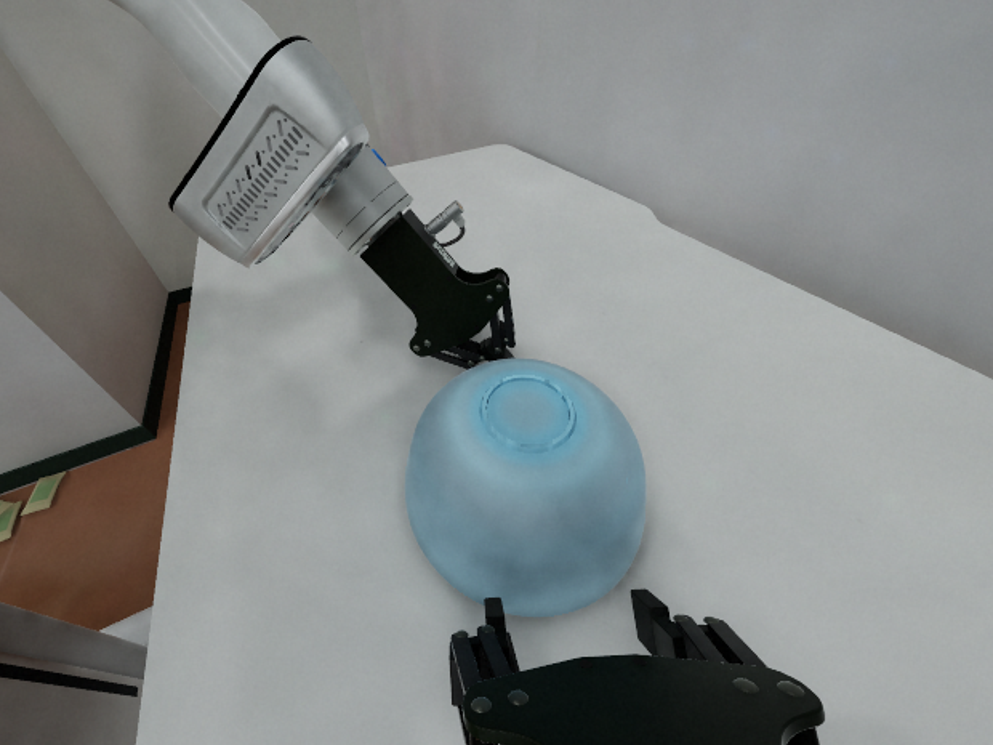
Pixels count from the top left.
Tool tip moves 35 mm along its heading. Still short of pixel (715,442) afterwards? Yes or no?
yes
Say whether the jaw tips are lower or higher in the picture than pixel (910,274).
lower
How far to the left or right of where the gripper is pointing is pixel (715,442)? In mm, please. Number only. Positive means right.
127
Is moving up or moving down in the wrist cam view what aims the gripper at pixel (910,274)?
up
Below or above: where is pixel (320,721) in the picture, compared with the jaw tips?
below
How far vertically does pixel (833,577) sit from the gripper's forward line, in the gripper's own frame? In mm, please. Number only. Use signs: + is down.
-5
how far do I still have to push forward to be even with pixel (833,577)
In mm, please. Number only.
40
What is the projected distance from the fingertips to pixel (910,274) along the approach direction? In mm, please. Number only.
125
